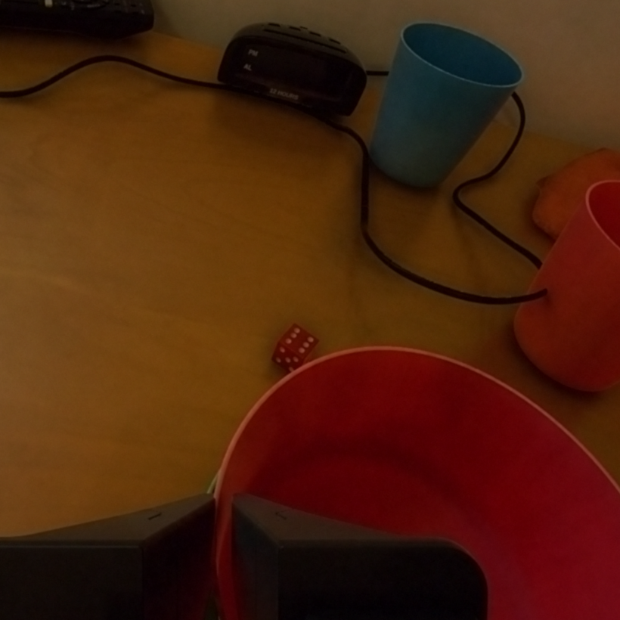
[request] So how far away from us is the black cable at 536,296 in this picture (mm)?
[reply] 298 millimeters.
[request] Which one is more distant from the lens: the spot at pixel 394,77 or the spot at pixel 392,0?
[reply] The spot at pixel 392,0.
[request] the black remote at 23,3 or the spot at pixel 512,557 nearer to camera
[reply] The spot at pixel 512,557.
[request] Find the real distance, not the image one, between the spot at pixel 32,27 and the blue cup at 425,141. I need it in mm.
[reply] 281 millimeters.
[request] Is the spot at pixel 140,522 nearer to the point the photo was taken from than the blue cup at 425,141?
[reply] Yes.
